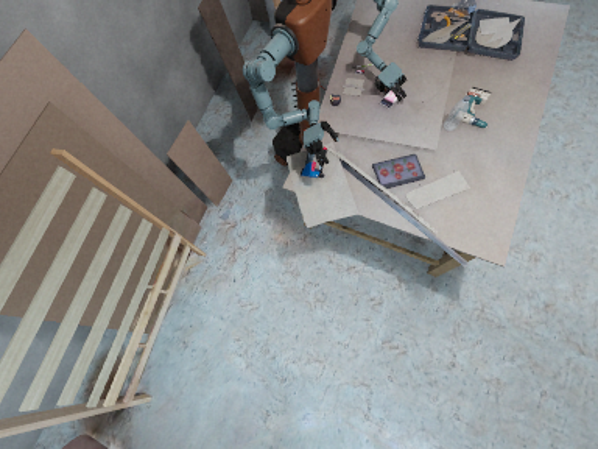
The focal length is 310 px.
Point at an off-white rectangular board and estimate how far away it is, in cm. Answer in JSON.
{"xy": [430, 197], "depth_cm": 165.9}
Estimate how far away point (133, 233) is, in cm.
204.6
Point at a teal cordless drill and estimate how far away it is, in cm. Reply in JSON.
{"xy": [471, 119], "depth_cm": 172.5}
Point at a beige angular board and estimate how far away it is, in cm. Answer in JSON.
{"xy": [315, 211], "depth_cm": 174.9}
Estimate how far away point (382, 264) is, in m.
2.368
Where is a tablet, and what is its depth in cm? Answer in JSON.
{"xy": [407, 172], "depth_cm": 171.7}
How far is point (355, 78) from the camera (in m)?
1.974
